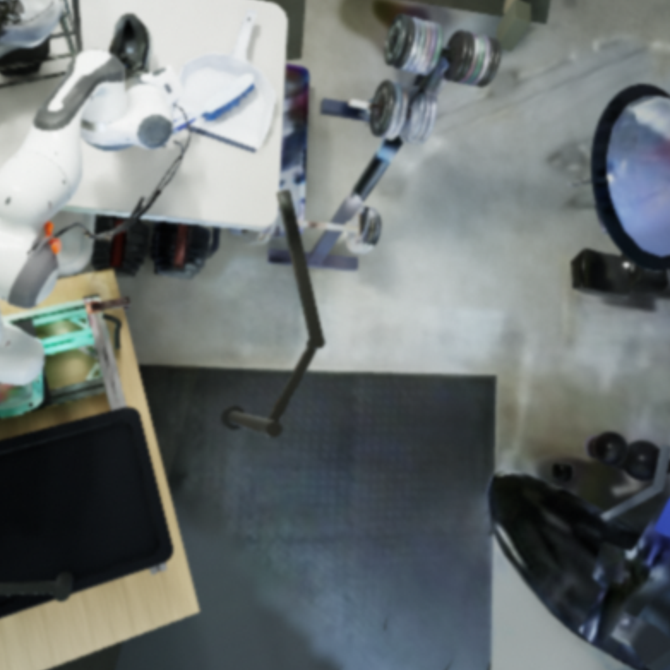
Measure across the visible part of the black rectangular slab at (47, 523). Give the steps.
Physical size ≈ 32.1 cm
Endpoints: (24, 433), (61, 573)
Size in the image = √((61 − 24)² + (573 − 433)²) = 145 px
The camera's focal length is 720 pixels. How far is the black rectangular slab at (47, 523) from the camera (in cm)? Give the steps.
Distance = focal length × physical size ÷ size in the image = 720 × 32.1 ÷ 145 = 159.4 cm
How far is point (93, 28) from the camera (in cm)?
177.2
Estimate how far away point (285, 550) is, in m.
2.670
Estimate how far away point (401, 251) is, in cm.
291.9
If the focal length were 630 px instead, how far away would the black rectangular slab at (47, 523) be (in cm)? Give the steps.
Distance = focal length × physical size ÷ size in the image = 630 × 32.1 ÷ 145 = 139.5 cm
